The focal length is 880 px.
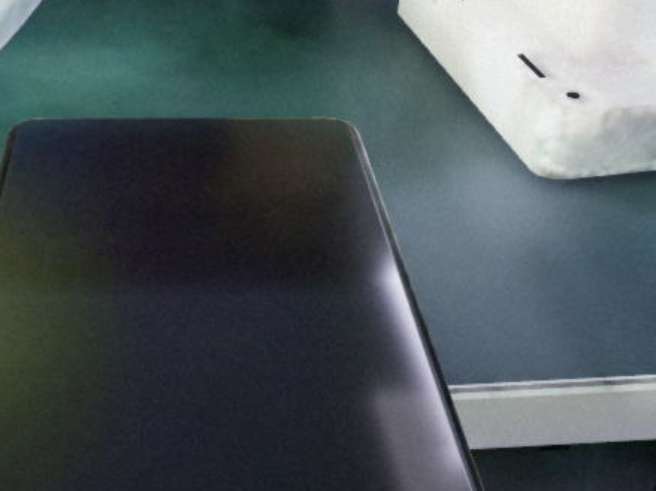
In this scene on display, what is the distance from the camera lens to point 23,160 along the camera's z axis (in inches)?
6.26

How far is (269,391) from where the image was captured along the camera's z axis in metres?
0.119

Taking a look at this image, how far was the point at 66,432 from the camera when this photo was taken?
109 millimetres

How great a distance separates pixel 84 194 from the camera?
0.152 m

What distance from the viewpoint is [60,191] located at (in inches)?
5.99

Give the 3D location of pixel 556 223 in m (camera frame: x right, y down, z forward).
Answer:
(0.063, -0.006, 0.263)

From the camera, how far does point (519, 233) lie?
25.8 centimetres

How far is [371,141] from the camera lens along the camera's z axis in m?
0.293

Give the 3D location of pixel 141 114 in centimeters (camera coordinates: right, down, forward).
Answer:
(-6.4, -4.5, 29.7)

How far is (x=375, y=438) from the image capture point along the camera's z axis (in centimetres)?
11.5

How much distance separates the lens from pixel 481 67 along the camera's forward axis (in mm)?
306

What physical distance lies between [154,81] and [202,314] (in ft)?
0.669

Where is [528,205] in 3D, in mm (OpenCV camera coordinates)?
(56, -11, 270)
